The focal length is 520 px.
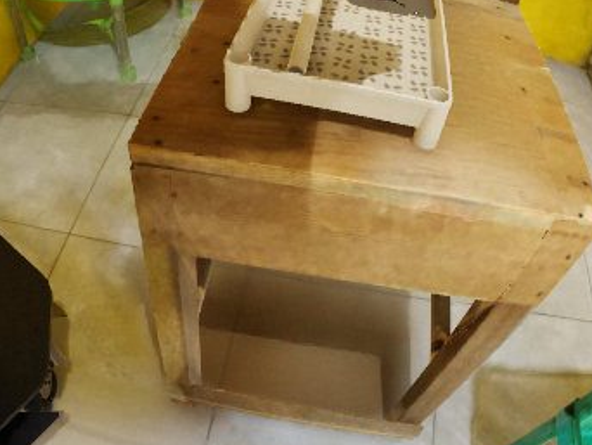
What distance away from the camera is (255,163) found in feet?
1.357

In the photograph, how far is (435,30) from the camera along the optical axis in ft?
1.672

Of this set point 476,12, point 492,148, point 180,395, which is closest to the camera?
point 492,148

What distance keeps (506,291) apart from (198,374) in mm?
543

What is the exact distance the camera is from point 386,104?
0.416 m

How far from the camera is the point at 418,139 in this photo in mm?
437

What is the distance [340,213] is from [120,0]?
1.046 m

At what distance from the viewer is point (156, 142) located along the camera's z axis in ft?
1.368

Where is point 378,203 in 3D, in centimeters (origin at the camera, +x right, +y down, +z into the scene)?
(6.8, -1.5, 42.9)

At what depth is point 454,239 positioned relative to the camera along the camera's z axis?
449mm

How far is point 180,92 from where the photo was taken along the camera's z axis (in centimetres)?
46.1

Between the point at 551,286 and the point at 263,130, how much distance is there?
1.062 ft

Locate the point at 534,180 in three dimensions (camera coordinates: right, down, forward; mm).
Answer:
(213, -35, 433)

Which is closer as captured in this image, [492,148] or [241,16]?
[492,148]

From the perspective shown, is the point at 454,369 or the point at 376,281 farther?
the point at 454,369

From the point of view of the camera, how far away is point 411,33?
52.5 centimetres

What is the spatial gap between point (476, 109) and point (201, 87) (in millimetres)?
266
